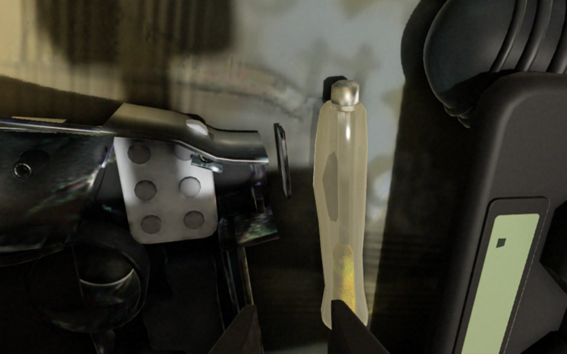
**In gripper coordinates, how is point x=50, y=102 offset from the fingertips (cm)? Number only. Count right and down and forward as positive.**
(-6.3, -5.4, 2.0)

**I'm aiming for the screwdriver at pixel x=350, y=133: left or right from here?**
right

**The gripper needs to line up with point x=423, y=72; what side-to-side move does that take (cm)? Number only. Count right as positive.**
3.7

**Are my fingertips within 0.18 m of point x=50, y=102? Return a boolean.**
True

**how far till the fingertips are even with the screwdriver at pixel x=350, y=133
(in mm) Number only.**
16

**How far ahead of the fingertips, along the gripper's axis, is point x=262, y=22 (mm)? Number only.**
28

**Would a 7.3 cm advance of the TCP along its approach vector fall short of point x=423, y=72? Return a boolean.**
False

